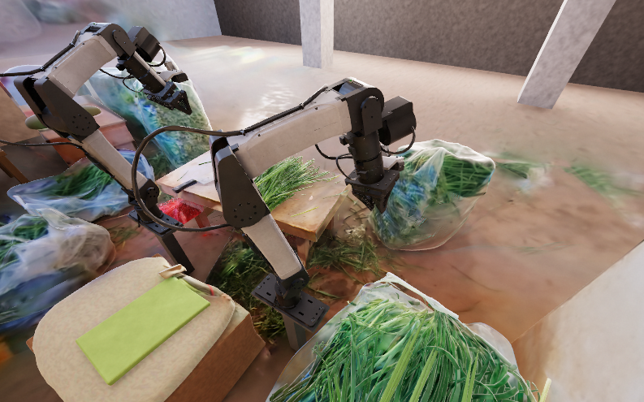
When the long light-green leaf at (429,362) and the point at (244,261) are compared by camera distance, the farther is the point at (244,261).
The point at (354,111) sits 15.3 inches from the camera.
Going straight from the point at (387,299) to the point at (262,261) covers 30.9 inches.
